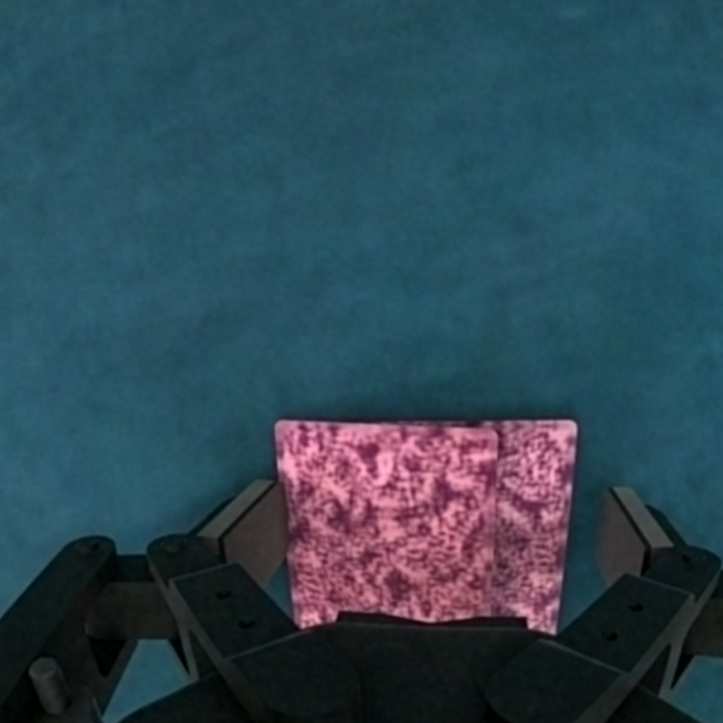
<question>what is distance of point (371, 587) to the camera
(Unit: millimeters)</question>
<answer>148 millimeters</answer>
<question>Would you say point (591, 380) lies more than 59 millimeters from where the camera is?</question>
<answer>yes</answer>
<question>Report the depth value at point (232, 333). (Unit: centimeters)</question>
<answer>14.5 centimeters</answer>
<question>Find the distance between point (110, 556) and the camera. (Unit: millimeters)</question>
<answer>102 millimeters</answer>
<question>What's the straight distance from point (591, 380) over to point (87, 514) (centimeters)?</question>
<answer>15.1 centimeters</answer>
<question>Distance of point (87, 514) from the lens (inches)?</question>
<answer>6.2 inches</answer>
